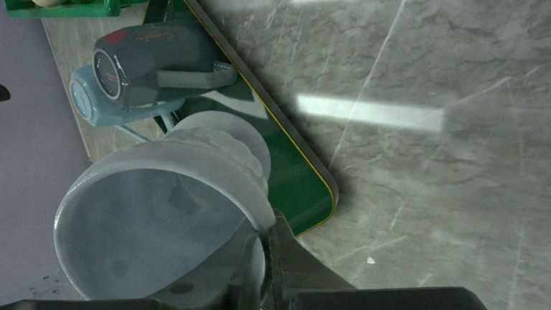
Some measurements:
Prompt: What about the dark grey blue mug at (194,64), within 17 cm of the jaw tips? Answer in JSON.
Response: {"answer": false}

